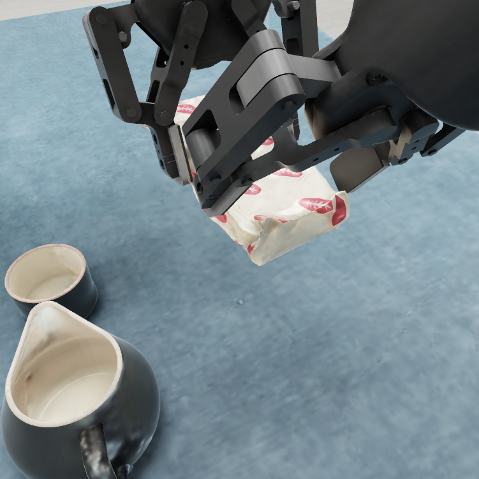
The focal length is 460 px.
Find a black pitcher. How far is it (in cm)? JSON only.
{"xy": [56, 416], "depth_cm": 30.2}
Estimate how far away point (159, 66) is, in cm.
27.7
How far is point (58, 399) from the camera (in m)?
0.310
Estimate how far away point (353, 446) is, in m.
0.295
